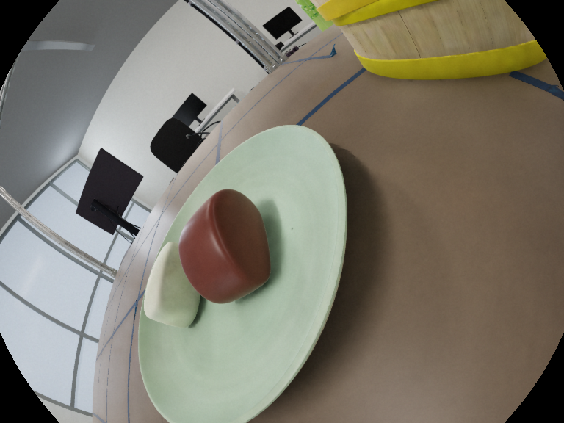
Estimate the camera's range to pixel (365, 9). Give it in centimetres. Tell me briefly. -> That's 8.1 cm.
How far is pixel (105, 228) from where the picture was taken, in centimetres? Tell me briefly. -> Somewhere near 82.1 cm.
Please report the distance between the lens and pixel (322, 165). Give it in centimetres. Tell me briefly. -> The depth is 9.0 cm.
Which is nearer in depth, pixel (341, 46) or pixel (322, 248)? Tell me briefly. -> It's pixel (322, 248).
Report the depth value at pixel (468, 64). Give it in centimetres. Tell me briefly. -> Close to 6.7 cm.
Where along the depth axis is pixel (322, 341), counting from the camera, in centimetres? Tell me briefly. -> The depth is 7.0 cm.
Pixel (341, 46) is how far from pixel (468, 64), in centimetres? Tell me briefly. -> Best guess: 26.1 cm.
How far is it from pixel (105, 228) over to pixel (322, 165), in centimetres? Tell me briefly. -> Looks like 118.5 cm.
